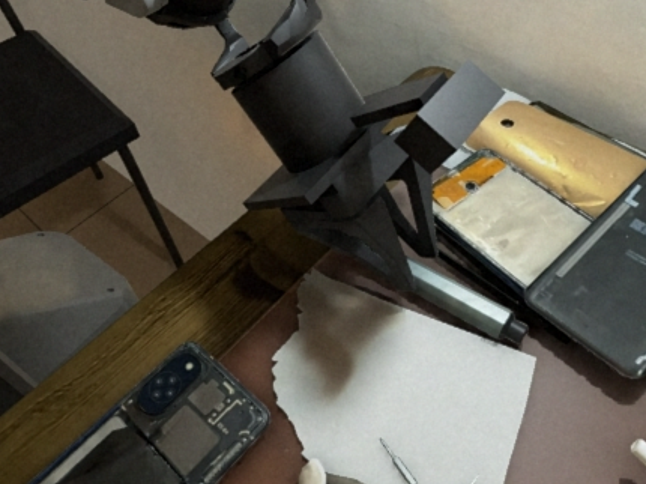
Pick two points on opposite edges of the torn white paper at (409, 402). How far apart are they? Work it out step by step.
True size ~ 13.9 cm
Endpoints: (275, 353), (515, 442)
Size in pixels = sqrt((515 - 275)**2 + (442 - 353)**2) = 256 px
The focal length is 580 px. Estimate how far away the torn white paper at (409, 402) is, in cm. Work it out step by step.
Depth = focal length * true size / size in pixels = 580 * 13.9 / 256 = 31.5 cm
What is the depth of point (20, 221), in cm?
144.8
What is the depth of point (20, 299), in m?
0.778
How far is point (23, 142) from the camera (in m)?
0.948
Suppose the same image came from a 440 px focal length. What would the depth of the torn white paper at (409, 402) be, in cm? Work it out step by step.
Depth = focal length * true size / size in pixels = 440 * 13.9 / 256 = 23.9 cm
